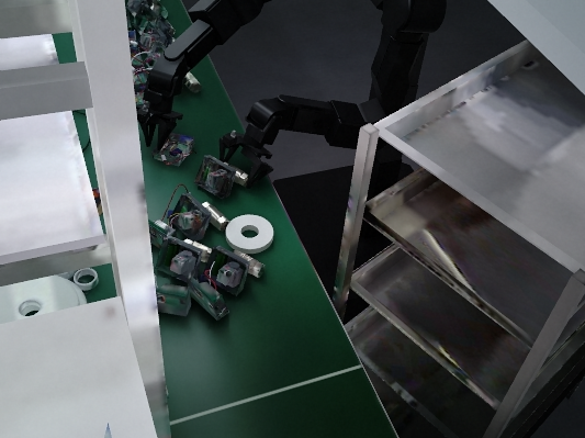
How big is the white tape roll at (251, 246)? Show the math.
True span: about 11.0 cm
Opposite edges: (226, 234), (273, 234)
Span in the image = 273 - 226 = 47 px
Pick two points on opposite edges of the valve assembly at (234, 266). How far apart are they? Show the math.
True span: about 9.4 cm
Opposite edges: (225, 290), (241, 252)
Span in the image = sqrt((241 - 225)^2 + (290 - 252)^2) = 41 px
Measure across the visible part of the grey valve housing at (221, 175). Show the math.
True span: about 8.6 cm
Opposite edges: (213, 194), (228, 163)
Span in the image = sqrt((228 - 213)^2 + (194 - 163)^2) = 34 px
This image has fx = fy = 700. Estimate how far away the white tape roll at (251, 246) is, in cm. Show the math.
Distance from the camera = focal length * true span / span in the image = 700 * 11.0 / 47 = 163.8 cm
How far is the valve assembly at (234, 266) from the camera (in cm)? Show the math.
Distance from the camera = focal length * true span / span in the image = 700 * 9.4 / 41 = 160.5 cm
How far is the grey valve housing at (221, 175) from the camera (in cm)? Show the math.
Distance from the camera = focal length * true span / span in the image = 700 * 8.6 / 34 = 177.1 cm
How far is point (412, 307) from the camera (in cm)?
157.6
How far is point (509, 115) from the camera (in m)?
1.400
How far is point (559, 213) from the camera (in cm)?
121.5
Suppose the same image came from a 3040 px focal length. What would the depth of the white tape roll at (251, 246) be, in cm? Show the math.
Distance from the camera = focal length * true span / span in the image = 3040 * 11.0 / 47 = 711.5 cm
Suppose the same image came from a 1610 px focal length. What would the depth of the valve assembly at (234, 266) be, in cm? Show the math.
Distance from the camera = focal length * true span / span in the image = 1610 * 9.4 / 41 = 369.1 cm
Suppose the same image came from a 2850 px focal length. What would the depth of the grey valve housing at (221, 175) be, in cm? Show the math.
Distance from the camera = focal length * true span / span in the image = 2850 * 8.6 / 34 = 720.9 cm
